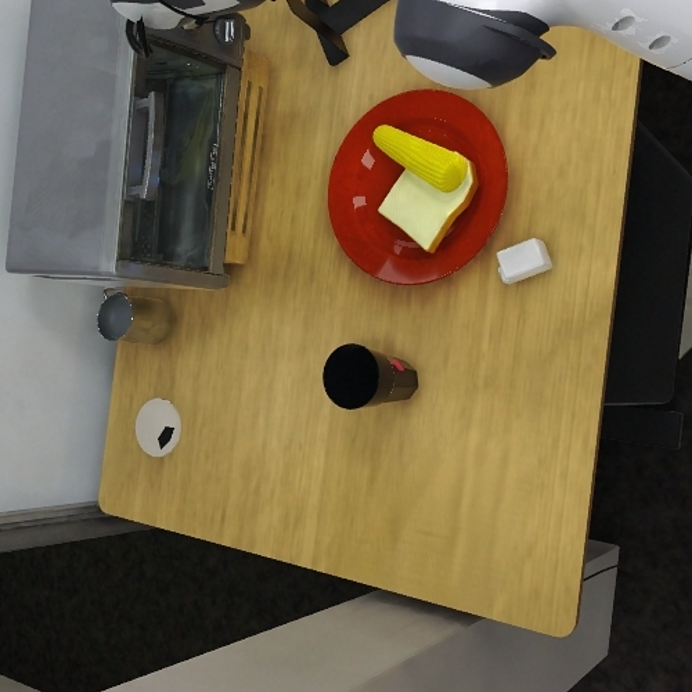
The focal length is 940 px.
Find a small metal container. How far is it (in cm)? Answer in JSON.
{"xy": [116, 309], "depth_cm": 140.6}
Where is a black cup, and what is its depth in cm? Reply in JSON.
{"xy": [354, 377], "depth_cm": 118.3}
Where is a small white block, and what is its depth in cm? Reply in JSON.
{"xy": [530, 256], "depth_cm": 111.9}
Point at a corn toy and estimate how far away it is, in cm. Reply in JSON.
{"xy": [426, 155], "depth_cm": 115.2}
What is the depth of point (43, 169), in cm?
123.6
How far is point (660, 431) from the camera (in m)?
1.793
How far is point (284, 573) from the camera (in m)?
2.206
